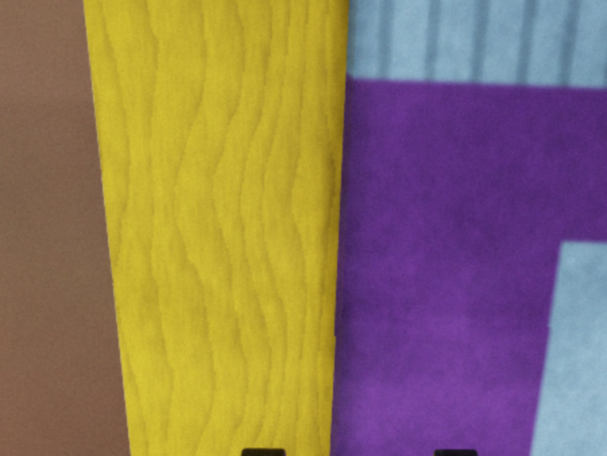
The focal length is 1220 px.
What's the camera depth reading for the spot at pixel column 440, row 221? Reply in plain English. The camera is 202 millimetres from the spot at pixel column 440, row 221.
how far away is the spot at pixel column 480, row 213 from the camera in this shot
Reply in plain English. 201 millimetres.
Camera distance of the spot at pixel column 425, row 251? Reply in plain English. 205 millimetres.
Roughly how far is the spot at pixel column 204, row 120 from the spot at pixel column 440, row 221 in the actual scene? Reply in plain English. Roughly 42 millimetres.
